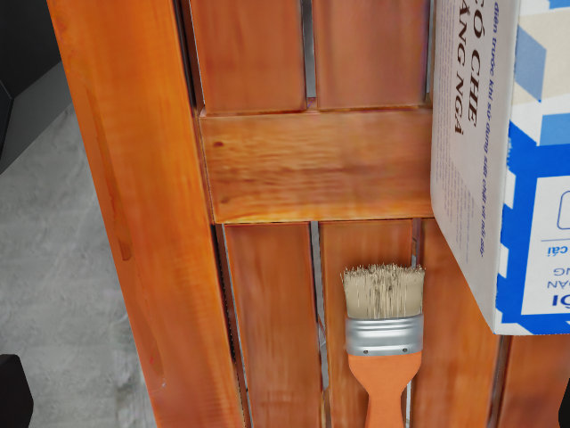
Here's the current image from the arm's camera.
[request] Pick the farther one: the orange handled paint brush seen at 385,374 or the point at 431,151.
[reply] It's the orange handled paint brush seen at 385,374.
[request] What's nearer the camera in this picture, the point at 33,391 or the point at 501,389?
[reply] The point at 501,389 is closest.
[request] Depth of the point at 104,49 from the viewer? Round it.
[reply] It's about 0.22m away.
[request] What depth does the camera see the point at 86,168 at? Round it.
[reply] Close to 0.81m.
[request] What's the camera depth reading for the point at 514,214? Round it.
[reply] That's 0.16m.
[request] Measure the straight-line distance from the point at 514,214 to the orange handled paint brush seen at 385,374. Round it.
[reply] That's roughly 0.15m.
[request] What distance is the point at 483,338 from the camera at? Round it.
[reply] The point at 483,338 sits about 0.28m away.
